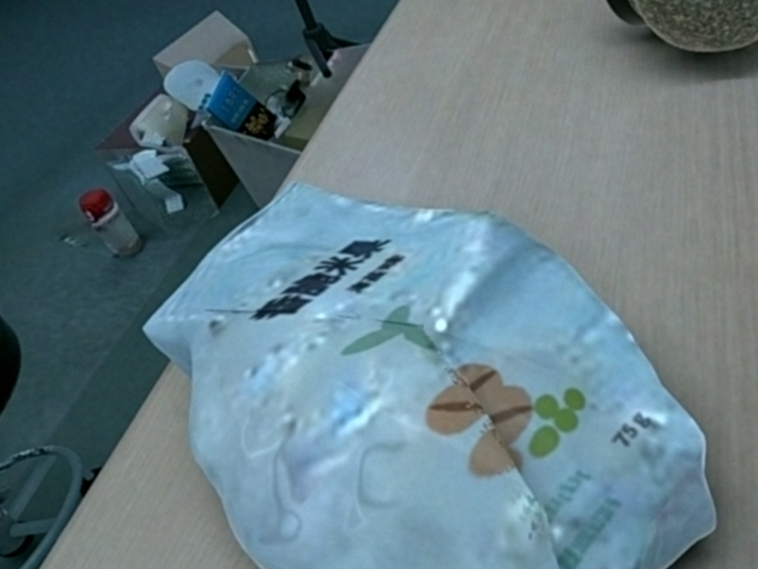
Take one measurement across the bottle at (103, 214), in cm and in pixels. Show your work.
True size ≈ 17.4 cm
Endpoints: (88, 191), (129, 253)
Size in pixels = sqrt((129 - 88)^2 + (253 - 191)^2) = 74 px
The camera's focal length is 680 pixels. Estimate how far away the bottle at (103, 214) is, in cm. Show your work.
Depth = focal length * true size / size in pixels = 680 * 17.4 / 74 = 159.9 cm
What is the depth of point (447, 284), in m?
0.183
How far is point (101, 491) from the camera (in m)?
0.219
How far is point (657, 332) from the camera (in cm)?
21.5
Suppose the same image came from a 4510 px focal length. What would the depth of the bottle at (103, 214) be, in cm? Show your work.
Depth = focal length * true size / size in pixels = 4510 * 17.4 / 74 = 1060.5 cm
